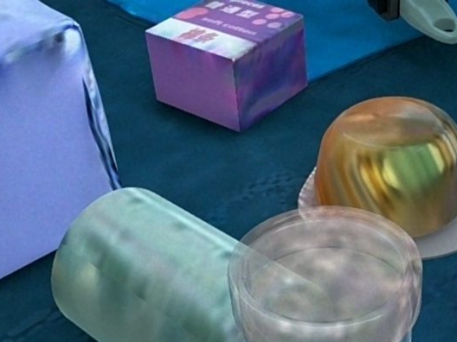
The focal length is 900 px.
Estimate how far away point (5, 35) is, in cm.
38.6
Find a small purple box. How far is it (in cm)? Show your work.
Position in the image: (260, 54)
Edge pixels: (151, 70), (306, 60)
Size in the image = √((306 − 151)² + (70 − 60)²) = 155 px
Physical size ≈ 9.2 cm
Depth = focal length × physical size ÷ size in the image = 900 × 9.2 ÷ 155 = 53.4 cm
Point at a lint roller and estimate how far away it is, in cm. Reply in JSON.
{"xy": [429, 15], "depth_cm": 53.8}
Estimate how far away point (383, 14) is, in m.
0.561
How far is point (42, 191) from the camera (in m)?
0.416
